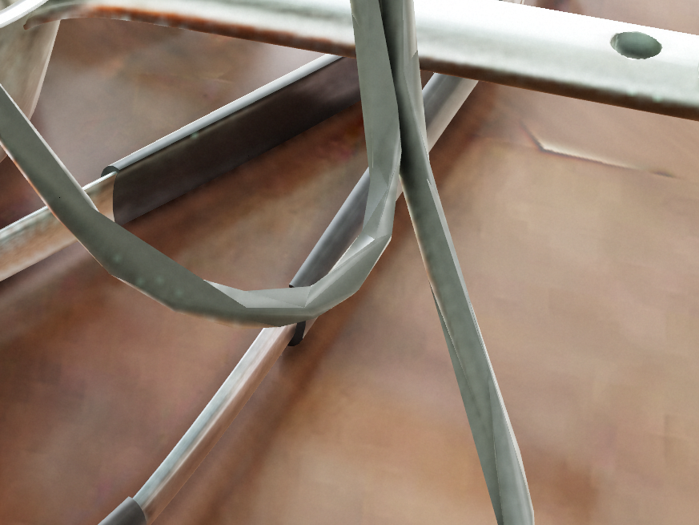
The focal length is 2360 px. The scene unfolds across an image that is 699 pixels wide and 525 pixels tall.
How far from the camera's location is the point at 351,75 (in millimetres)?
640

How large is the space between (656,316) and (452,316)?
0.22 metres

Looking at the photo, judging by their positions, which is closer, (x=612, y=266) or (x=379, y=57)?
(x=379, y=57)

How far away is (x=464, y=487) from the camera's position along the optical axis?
563 millimetres

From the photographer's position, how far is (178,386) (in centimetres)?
57.6

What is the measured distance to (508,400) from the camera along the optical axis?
583 mm

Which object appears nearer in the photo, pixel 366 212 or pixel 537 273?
pixel 366 212

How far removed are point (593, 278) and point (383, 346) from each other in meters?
0.06

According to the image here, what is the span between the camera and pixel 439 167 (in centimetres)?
63.5

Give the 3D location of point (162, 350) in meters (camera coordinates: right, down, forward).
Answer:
(-0.046, 0.022, 0.583)

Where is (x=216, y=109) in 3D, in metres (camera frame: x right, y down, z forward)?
(-0.036, -0.042, 0.642)

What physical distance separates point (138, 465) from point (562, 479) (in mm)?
102

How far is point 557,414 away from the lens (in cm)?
58.1

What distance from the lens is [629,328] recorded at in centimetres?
60.3

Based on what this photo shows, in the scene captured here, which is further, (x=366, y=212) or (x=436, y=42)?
(x=436, y=42)

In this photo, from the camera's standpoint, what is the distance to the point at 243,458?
0.56m

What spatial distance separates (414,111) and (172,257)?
0.20 meters

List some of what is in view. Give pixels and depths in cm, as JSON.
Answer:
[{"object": "utensil", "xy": [243, 133], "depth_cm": 62.2}]
